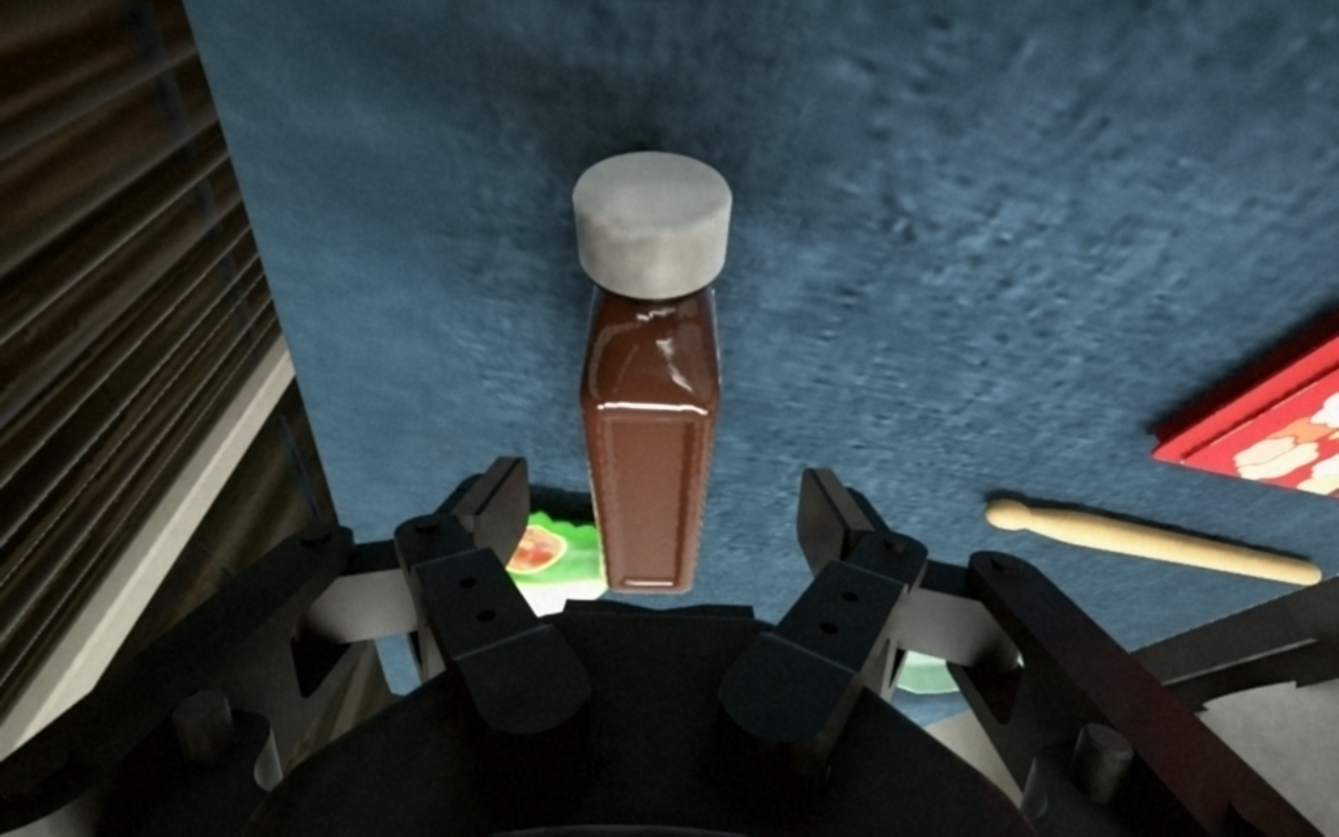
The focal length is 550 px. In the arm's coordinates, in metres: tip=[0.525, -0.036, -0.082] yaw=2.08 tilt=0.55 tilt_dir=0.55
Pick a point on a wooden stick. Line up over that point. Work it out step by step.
Wooden stick: pixel (1305, 572)
Where the gripper would land: (664, 466)
Offset right in the image ≈ 0.376 m
Offset up in the image ≈ -0.159 m
Image right, in the arm's axes = (cos(yaw), sin(yaw)) = (cos(2.08), sin(2.08)) = (-0.487, 0.873)
Image up, in the arm's axes = (-sin(yaw), cos(yaw)) = (-0.873, -0.487)
Move = offset right · image right + offset up · image up = 0.376 · (-0.487, 0.873) + (-0.159) · (-0.873, -0.487) = (-0.044, 0.406) m
New position = tip + move = (0.525, -0.036) + (-0.044, 0.406) = (0.481, 0.370) m
Length of the move = √((-0.044)² + 0.406²) = 0.408 m
Lined up before moving (within 0.02 m)? 0.408 ≥ 0.02, so no
